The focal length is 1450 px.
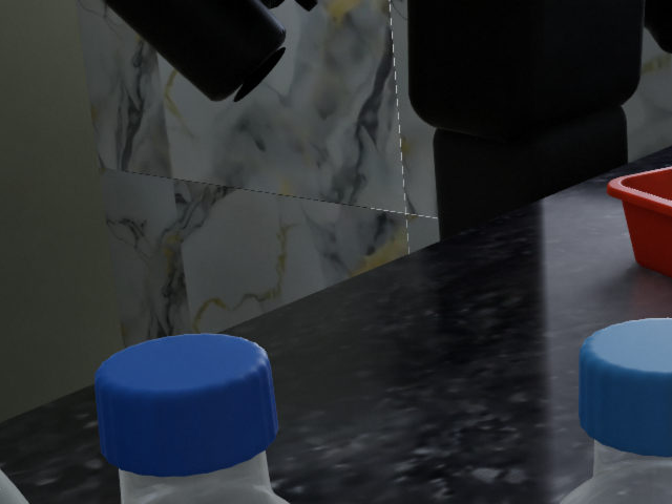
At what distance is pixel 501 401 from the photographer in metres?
0.851

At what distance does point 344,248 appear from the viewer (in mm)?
2588

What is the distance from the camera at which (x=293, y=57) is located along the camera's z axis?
254.7 cm

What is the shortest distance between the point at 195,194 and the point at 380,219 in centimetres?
48.3

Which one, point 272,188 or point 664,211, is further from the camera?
point 272,188

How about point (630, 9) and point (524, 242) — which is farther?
point (630, 9)

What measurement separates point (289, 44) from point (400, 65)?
256mm

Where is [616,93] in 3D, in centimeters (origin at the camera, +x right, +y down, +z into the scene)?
(27.9, -15.7, 144.7)

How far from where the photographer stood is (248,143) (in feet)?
8.823

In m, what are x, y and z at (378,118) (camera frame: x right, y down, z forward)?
(0.072, -0.225, 2.447)

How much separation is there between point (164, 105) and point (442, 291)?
184.6 cm

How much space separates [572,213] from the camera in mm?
1223

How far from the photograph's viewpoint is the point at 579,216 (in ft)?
3.976

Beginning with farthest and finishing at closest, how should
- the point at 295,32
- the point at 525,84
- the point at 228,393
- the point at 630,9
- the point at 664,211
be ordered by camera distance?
1. the point at 295,32
2. the point at 630,9
3. the point at 525,84
4. the point at 664,211
5. the point at 228,393

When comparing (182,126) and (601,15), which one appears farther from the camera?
(182,126)

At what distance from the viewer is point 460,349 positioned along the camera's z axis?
94.0 centimetres

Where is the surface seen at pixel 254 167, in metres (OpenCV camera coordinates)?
(-0.151, -0.157, 2.695)

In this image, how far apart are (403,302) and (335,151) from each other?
1.516 metres

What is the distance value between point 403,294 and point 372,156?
1.438 m

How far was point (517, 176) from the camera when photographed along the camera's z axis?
4.549 feet

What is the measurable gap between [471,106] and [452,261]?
28.3 cm

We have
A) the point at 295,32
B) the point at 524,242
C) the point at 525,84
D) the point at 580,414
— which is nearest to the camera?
the point at 580,414

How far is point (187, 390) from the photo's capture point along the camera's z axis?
0.794 ft
